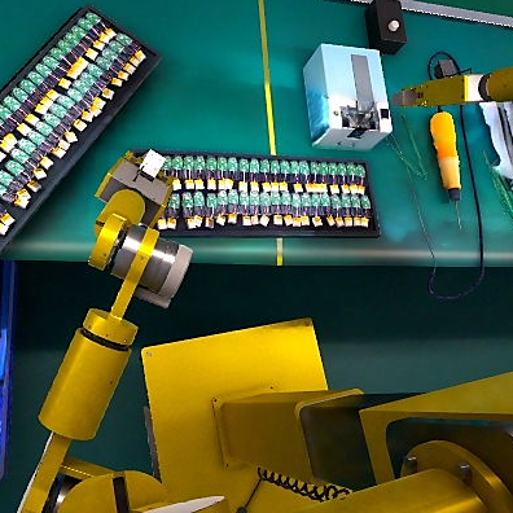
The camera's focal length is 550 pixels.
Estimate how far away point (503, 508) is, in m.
0.342
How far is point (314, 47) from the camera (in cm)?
117.7
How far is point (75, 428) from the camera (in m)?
0.582
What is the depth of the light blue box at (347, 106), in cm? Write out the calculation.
Actual span ≈ 20.7 cm
Endpoints: (340, 45), (353, 150)
Apparent span = sqrt((353 - 340)^2 + (150 - 45)^2) = 106 px
Distance from the camera = focal length * actual span / apparent span = 550 * 20.7 / 106 = 107.4 cm
